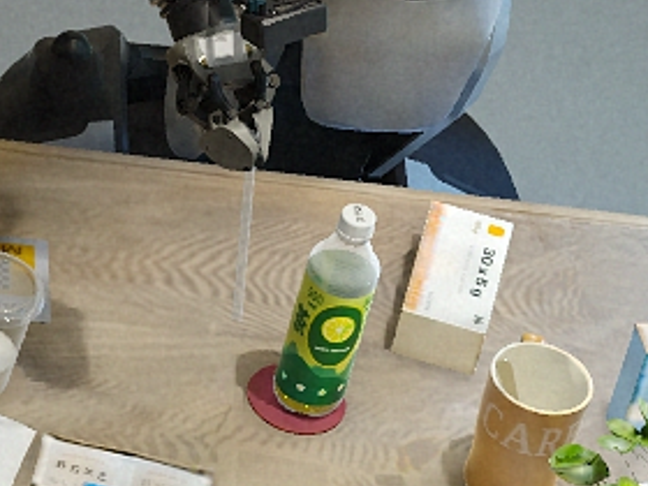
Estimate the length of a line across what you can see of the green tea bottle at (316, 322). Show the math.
Actual size ≈ 6.4 cm
Edge pixels: (291, 315), (362, 335)
Size in pixels = sqrt((362 - 291)^2 + (335 - 315)^2) = 74 px
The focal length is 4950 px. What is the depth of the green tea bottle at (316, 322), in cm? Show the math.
Distance from the camera = focal length * actual size / size in pixels = 4950 * 6.4 / 74 = 428.1 cm
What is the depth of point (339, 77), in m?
4.620
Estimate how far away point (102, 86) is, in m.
5.244
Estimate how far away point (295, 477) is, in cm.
430.8
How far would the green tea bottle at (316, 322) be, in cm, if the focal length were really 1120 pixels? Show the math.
Distance from the camera = focal length * actual size / size in pixels = 1120 * 6.4 / 74 = 96.9 cm
